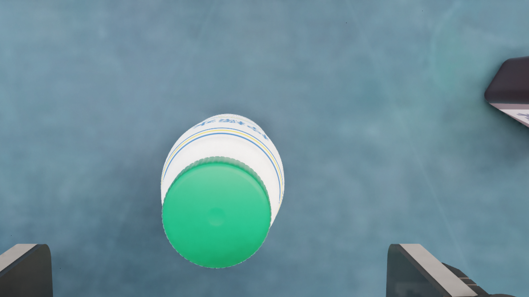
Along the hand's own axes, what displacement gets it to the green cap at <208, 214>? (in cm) left: 0.7 cm / up: 0.2 cm / forward: 5.7 cm
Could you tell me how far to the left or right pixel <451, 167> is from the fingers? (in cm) right: 15.9 cm
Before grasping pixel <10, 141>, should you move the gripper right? no
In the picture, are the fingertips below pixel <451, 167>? yes
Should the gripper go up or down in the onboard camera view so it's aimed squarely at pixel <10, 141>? up
